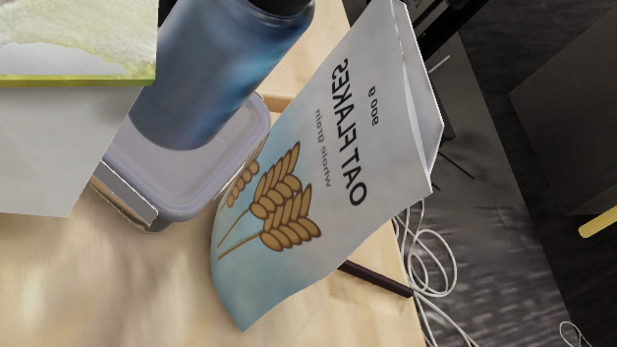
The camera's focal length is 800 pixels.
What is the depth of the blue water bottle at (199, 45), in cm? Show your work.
Real span ≈ 8.6 cm
Edges: (166, 19), (256, 89)
Span in the image = √((256 − 166)² + (89 − 19)²) = 114 px
Depth = focal length × real span / span in the image = 800 × 8.6 / 114 = 60.4 cm
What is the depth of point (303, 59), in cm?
90.1
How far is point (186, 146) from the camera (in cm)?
65.6
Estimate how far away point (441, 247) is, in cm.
224.8
